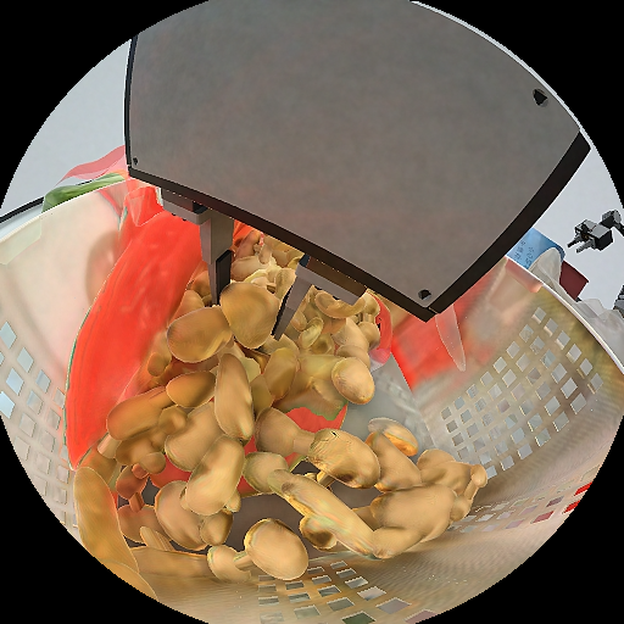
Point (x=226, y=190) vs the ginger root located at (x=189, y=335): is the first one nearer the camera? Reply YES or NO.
YES.
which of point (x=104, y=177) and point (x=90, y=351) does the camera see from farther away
Point (x=104, y=177).
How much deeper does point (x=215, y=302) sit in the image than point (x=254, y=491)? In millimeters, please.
~47 mm.
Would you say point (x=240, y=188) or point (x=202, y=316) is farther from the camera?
Point (x=202, y=316).
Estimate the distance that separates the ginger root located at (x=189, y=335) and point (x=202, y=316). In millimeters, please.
~17 mm.
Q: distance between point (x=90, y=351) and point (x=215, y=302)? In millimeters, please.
~95 mm.
